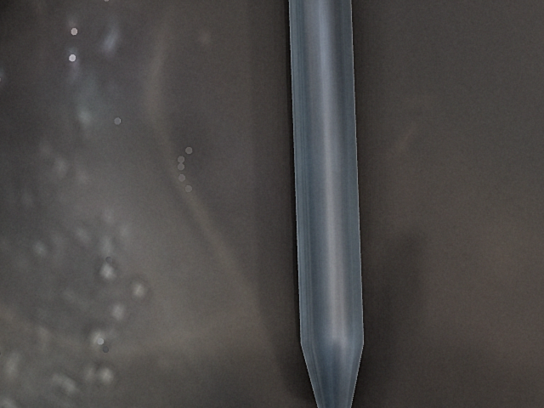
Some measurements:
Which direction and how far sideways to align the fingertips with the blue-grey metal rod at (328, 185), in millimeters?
11mm right

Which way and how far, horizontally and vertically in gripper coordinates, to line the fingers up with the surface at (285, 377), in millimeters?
1mm right, then 59mm down

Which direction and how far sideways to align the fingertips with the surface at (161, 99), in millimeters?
31mm left

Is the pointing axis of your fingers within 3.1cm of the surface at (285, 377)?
No

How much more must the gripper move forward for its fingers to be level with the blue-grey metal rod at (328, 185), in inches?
~2.5in

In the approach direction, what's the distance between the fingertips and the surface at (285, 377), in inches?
~2.3in

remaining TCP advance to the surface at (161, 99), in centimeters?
~9.3cm

